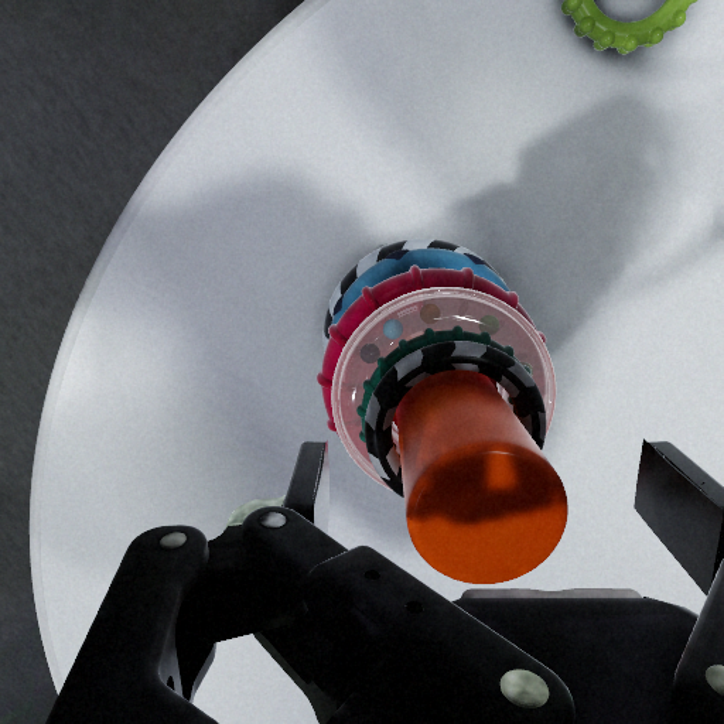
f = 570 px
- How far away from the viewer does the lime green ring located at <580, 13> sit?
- approximately 10.6 inches
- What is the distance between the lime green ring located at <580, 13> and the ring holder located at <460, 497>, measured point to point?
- approximately 9.8 inches
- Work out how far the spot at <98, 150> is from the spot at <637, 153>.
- approximately 51.2 inches
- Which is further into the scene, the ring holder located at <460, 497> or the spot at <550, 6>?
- the spot at <550, 6>
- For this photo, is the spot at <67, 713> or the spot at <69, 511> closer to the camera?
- the spot at <67, 713>
